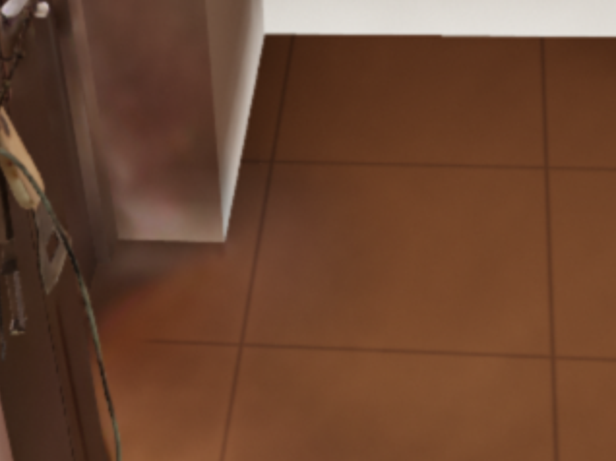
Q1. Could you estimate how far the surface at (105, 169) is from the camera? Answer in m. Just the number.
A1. 2.83

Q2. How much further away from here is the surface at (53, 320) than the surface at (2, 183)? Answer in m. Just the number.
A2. 1.11

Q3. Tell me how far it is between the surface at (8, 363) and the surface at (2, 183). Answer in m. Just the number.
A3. 1.03

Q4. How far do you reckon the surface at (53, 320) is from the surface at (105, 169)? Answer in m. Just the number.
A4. 0.73

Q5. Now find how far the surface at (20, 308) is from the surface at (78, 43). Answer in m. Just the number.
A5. 1.61

